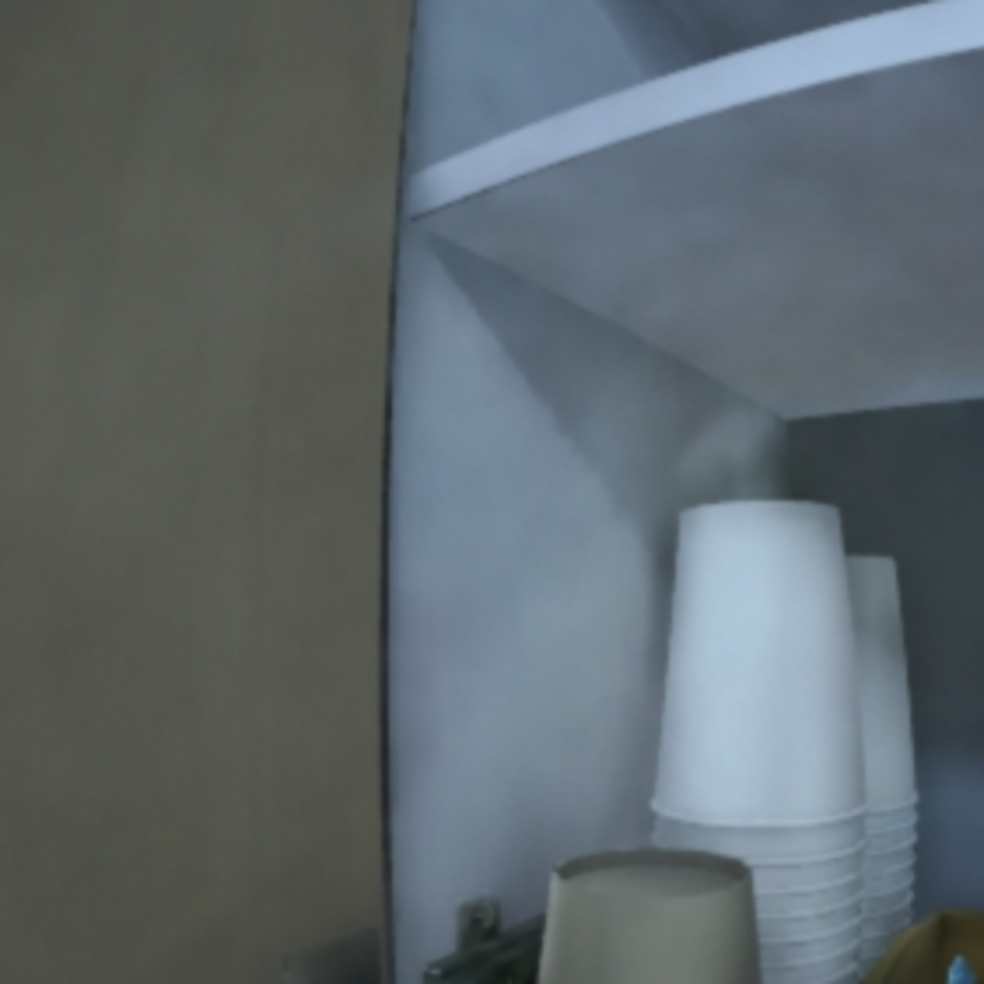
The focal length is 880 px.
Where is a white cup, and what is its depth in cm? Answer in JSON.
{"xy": [779, 719], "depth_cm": 27.0}
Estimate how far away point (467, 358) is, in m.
0.247
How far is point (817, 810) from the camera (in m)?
0.266
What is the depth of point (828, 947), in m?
0.266
